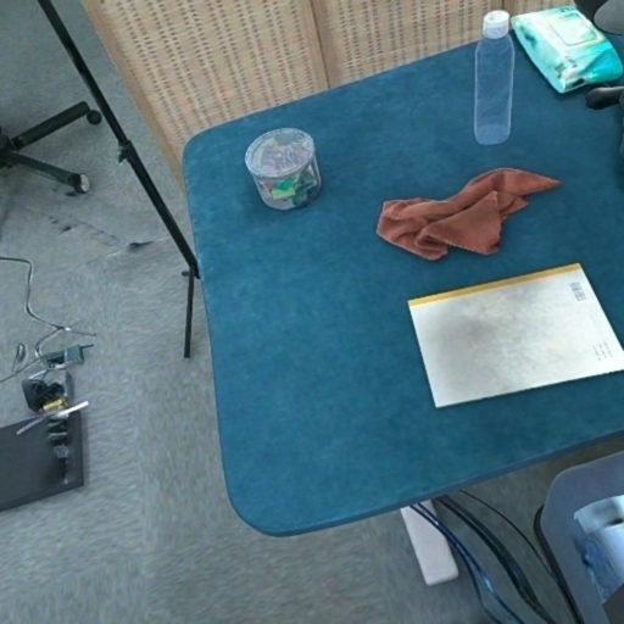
camera-to-clear bottle at column 492, row 132 distance: 0.869 meters.
lens-to-clear plastic jar at column 271, row 194 distance: 0.879 meters.
the spot at pixel column 74, row 458 camera range: 1.538 meters.
dist the reddish brown cloth at column 472, row 217 to the spot at pixel column 397, row 377: 0.245 meters.
camera depth of the spot at pixel column 517, row 90: 0.946 meters.
distance between the spot at pixel column 517, row 90 and the clear plastic jar at column 271, row 194: 0.425 meters.
